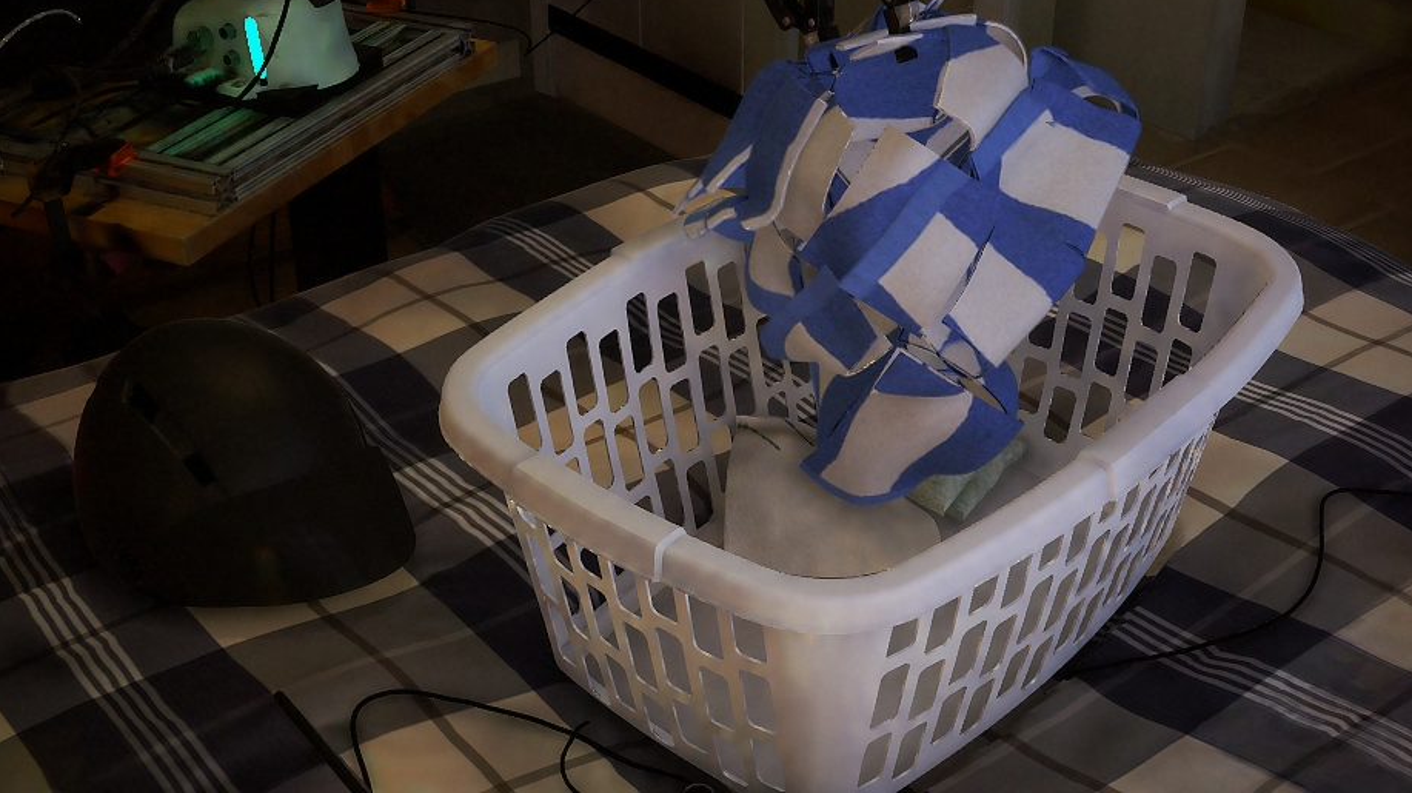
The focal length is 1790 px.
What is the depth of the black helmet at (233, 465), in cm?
132.4
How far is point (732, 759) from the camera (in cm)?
123.4
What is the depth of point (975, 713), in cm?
127.8
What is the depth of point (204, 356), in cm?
134.8
